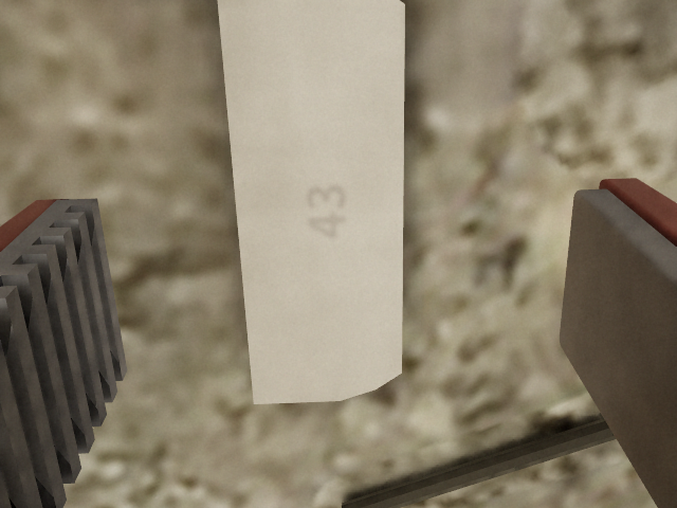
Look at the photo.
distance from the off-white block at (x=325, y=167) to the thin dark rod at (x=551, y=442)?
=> around 77 millimetres
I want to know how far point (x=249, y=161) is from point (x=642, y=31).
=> around 67 millimetres
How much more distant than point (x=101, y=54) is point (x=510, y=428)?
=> around 30 millimetres
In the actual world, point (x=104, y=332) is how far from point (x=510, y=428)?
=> around 97 millimetres
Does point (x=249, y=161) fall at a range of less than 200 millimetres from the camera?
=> yes
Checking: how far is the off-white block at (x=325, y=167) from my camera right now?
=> around 102 millimetres
